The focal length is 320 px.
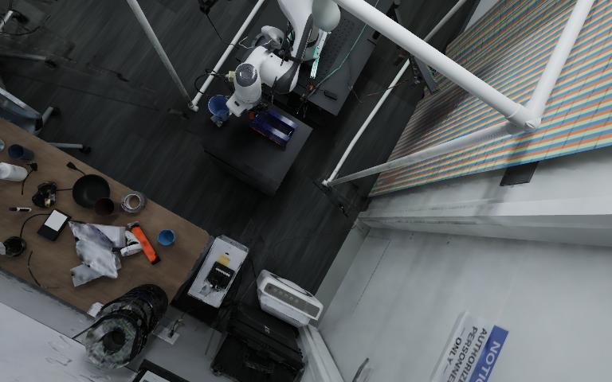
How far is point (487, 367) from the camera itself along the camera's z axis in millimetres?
933

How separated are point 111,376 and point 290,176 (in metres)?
1.63

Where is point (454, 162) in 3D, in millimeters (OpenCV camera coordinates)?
(672, -128, 1437)

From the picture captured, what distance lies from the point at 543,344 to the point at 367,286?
120.5 cm

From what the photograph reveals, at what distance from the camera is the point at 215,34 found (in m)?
2.50

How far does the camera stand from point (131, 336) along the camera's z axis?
3.947 feet

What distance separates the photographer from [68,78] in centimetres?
231.5

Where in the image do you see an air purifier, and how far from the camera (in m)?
[300, 311], 1.961 m

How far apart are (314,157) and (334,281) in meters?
0.98

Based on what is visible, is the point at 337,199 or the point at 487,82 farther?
the point at 337,199

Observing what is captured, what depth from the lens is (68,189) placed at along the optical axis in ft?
5.20

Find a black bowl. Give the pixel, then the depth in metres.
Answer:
[88,193], 1.599 metres

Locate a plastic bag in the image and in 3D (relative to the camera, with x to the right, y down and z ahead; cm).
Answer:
(90, 255), at (-101.3, 30.5, 149.4)

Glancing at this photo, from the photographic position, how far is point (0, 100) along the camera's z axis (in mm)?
1466

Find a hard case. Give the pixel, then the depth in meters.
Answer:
(267, 349), 1.772 meters

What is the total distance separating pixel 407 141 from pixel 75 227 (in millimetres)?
2049

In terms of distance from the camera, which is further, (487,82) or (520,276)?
(487,82)

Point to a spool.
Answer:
(100,338)

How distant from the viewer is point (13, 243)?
1.48 metres

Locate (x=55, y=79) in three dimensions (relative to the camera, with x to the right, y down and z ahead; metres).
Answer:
(-1.815, -0.811, 2.302)

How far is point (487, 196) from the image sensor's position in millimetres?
1162

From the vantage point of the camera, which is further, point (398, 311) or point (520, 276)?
point (398, 311)
